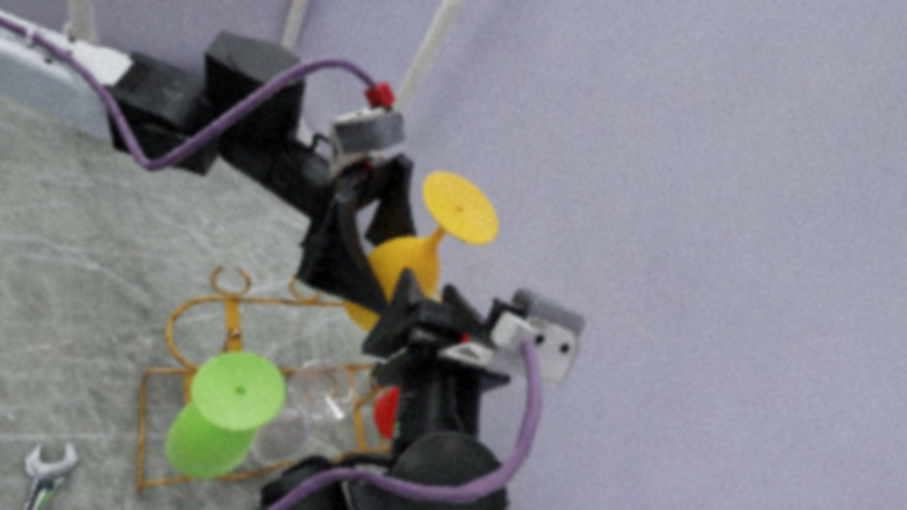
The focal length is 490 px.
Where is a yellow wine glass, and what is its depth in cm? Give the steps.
Pixel: (478, 219)
Opposite edges: (381, 286), (479, 189)
Apparent size = √((479 − 381)² + (286 − 189)²) = 138 px
Physical size ≈ 12.7 cm
Depth = focal length × physical size ÷ apparent size = 490 × 12.7 ÷ 138 = 45.1 cm
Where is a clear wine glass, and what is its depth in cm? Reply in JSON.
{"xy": [330, 398], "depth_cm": 49.2}
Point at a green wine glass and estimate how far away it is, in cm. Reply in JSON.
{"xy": [231, 410], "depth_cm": 43.6}
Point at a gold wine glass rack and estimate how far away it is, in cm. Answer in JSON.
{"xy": [229, 344], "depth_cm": 46.4}
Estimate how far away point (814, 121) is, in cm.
47.0
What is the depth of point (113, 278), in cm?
73.4
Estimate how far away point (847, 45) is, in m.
0.443
